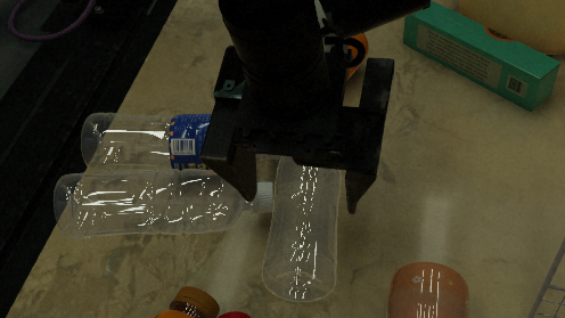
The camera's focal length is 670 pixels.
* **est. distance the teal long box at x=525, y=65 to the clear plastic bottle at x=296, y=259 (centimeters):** 36.0
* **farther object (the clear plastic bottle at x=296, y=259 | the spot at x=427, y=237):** spot at x=427, y=237
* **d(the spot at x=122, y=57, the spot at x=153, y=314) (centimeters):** 40.9
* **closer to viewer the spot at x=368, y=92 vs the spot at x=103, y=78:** spot at x=368, y=92
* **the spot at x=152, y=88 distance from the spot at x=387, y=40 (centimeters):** 30.6
